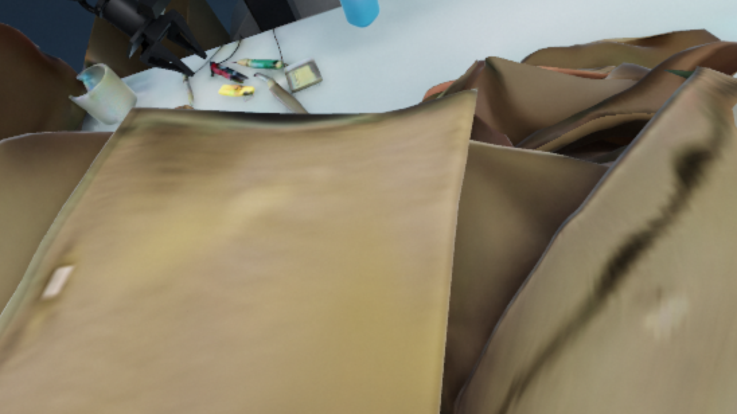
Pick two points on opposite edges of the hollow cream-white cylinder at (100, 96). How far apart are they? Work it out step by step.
Real size: about 9.0 cm
Edges: (87, 111), (118, 76)
Apparent size = sqrt((118 - 87)^2 + (111 - 76)^2) = 47 px
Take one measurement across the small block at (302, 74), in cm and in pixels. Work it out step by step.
Real size: about 5.8 cm
Edges: (288, 81), (318, 67)
Apparent size = sqrt((318 - 288)^2 + (81 - 67)^2) = 33 px
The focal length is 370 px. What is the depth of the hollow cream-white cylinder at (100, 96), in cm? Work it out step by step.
Depth = focal length * real size / apparent size = 370 * 9.0 / 47 = 70.9 cm
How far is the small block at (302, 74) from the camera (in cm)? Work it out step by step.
Depth = focal length * real size / apparent size = 370 * 5.8 / 33 = 65.0 cm
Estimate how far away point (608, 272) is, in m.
0.17
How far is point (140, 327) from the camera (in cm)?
19.4
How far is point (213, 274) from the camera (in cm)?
20.0
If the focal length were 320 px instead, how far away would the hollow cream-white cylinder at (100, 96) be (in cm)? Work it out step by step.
Depth = focal length * real size / apparent size = 320 * 9.0 / 47 = 61.3 cm
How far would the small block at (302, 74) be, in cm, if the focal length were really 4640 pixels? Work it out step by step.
Depth = focal length * real size / apparent size = 4640 * 5.8 / 33 = 815.5 cm
